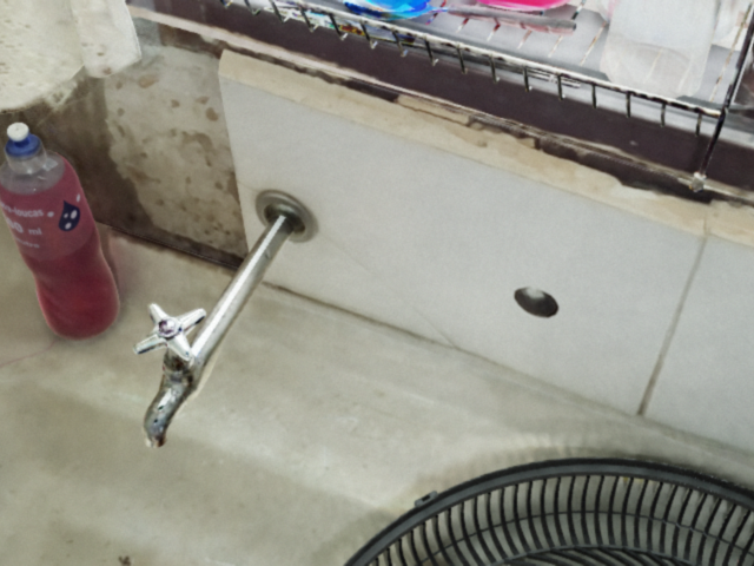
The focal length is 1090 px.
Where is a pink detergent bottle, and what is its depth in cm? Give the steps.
Position in the image: (30, 209)
Endpoints: (22, 259), (97, 230)
Size in the image = sqrt((97 - 22)^2 + (259 - 230)^2) = 80 px
Real size: about 6.4 cm
Depth = focal length * real size / size in the image = 1090 * 6.4 / 80 = 87.2 cm
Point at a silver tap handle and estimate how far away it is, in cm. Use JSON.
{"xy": [171, 333], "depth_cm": 68.9}
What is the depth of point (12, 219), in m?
0.847
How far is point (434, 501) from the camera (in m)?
0.818
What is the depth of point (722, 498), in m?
0.830
